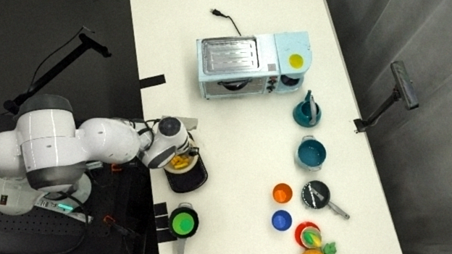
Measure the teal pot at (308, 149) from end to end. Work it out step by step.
Physical span ≈ 13.0 cm
Edges: (305, 169), (316, 140)
Apparent span = √((316 - 305)² + (169 - 140)²) = 31 px
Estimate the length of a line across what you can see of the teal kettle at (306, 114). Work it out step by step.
Physical span ≈ 12.6 cm
Edges: (298, 125), (316, 102)
Apparent span = √((316 - 298)² + (125 - 102)²) = 29 px
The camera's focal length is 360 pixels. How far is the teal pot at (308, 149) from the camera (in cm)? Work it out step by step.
Distance = focal length · physical span / apparent span = 360 · 13.0 / 31 = 151.0 cm
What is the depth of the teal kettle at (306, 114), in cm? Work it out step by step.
Distance = focal length · physical span / apparent span = 360 · 12.6 / 29 = 156.4 cm
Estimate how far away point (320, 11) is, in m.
1.72
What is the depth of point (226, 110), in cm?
154.7
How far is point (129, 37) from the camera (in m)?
2.54
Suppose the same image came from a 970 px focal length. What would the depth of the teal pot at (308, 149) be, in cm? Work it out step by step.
Distance = focal length · physical span / apparent span = 970 · 13.0 / 31 = 406.8 cm
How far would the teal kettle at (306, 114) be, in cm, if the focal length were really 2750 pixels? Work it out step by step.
Distance = focal length · physical span / apparent span = 2750 · 12.6 / 29 = 1194.8 cm
